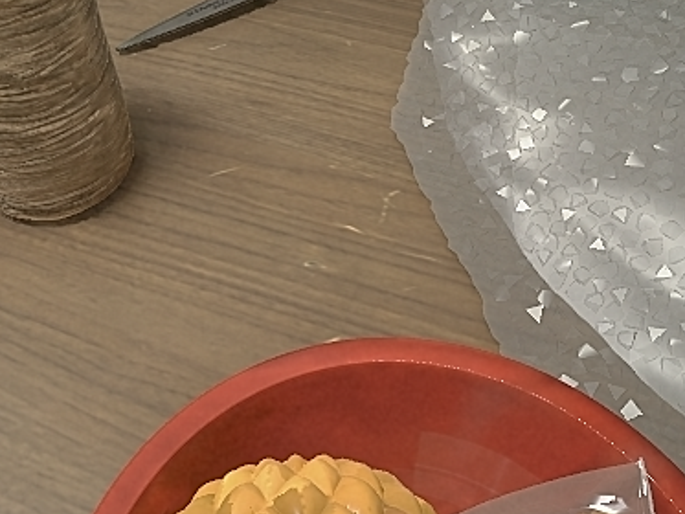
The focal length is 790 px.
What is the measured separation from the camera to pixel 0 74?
0.855ft

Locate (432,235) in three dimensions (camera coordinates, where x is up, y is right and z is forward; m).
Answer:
(0.009, 0.035, 0.319)

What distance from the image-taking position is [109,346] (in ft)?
0.934

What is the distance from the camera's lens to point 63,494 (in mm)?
251

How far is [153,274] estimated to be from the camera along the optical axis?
30.5 cm

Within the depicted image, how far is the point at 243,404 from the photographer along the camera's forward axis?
214 millimetres

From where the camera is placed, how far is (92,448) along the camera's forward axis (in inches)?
10.26

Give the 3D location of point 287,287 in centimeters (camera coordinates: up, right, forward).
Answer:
(-1.2, -2.2, 30.3)

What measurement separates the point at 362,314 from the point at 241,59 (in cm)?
16.1

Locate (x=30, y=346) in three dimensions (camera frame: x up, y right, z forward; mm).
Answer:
(-33, -116, 284)

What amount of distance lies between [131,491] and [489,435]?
0.102 m

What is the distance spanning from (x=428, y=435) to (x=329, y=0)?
0.263 m

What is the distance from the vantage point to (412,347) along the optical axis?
22.5 cm

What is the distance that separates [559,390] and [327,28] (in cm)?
24.8

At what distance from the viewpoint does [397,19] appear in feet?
1.335

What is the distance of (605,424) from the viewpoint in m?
0.212

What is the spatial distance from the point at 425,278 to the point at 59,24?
16.3cm

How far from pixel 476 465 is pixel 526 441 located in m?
0.019
